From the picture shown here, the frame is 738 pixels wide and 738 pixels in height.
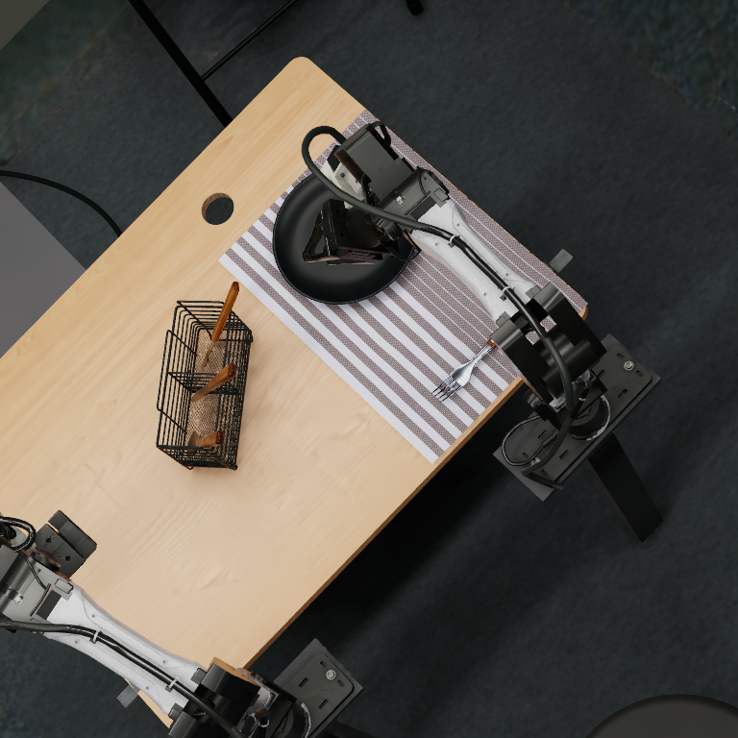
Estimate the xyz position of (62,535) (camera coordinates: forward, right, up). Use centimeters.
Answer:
(227.5, -36.1, -19.7)

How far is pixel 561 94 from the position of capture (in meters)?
3.403

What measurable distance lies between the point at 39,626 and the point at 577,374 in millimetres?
651

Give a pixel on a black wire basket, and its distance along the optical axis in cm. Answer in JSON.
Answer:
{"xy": [213, 464], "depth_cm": 262.2}

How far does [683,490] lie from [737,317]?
306mm

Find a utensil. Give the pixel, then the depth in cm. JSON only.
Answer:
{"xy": [231, 303], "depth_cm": 256.2}

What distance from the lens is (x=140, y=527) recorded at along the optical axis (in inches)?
105.16

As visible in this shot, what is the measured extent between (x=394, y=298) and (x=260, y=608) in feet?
1.518

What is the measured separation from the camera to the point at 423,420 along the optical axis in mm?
2604

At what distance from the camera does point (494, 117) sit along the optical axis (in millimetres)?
3425

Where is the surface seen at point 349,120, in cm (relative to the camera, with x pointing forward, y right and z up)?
(276.8, -2.8, 35.6)

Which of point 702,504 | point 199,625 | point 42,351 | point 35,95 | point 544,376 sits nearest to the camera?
point 544,376

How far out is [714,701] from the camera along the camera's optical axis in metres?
2.625

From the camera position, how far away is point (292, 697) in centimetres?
244.1

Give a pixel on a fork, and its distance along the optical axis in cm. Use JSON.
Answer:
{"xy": [464, 371], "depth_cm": 260.4}

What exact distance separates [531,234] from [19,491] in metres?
1.065

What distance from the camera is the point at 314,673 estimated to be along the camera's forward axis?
252.3 cm

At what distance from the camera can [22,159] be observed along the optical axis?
3658mm

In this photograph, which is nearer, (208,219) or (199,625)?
(199,625)
